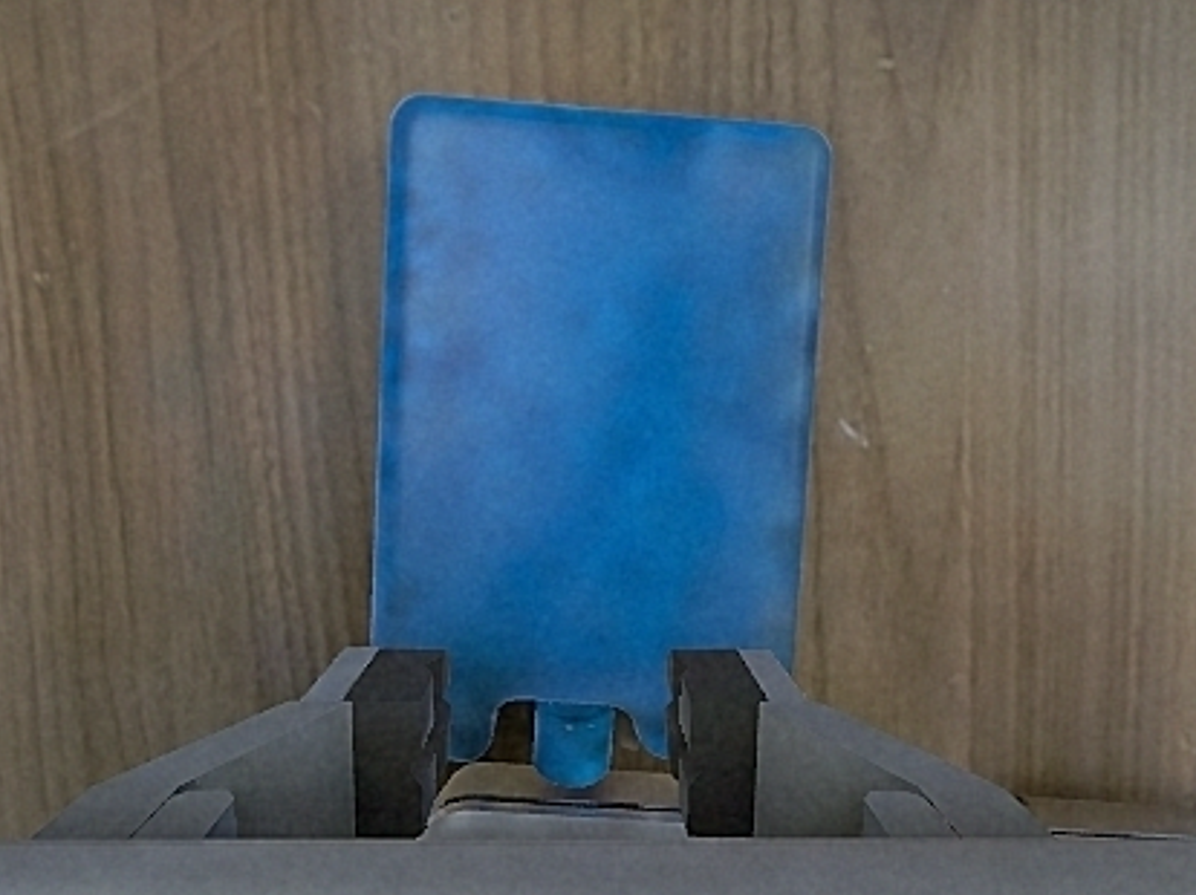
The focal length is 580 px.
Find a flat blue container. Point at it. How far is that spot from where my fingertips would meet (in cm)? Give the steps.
Where the fingertips would meet: pixel (558, 693), depth ~ 9.0 cm
Flat blue container: pixel (570, 547), depth ~ 11.8 cm
Ahead = object depth - fingertip depth = 11.8 - 9.0 = 2.8 cm
Right of the fingertips ~ 0.1 cm
Down from the fingertips ~ -1.7 cm
Total distance = sqrt(ahead**2 + right**2 + down**2) = sqrt(2.8**2 + 0.1**2 + (-1.7)**2) = 3.3 cm
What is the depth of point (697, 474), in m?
0.117
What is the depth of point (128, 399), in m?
0.136
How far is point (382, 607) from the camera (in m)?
0.119
